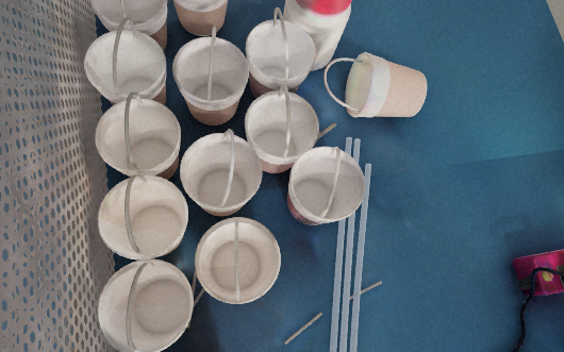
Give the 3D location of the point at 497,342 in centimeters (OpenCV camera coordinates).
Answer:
(24.0, 18.6, 42.8)

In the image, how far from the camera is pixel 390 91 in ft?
1.425

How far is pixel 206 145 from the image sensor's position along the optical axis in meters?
0.380

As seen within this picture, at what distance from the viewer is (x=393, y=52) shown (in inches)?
20.66

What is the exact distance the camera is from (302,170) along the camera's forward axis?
1.373 feet

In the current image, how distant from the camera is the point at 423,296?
431 millimetres

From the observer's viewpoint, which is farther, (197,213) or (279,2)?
(279,2)

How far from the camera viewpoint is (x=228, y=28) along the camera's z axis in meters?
0.498

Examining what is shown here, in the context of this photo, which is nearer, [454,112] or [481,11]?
[454,112]

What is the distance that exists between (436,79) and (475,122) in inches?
3.03

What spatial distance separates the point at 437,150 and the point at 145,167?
13.82 inches

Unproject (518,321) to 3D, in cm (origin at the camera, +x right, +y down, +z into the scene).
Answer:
(27.1, 16.7, 43.8)

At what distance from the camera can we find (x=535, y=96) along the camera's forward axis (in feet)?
1.768

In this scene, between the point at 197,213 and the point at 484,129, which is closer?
the point at 197,213

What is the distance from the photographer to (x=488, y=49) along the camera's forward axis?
1.809 feet

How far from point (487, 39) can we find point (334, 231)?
0.370 meters

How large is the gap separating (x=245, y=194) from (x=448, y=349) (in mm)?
278
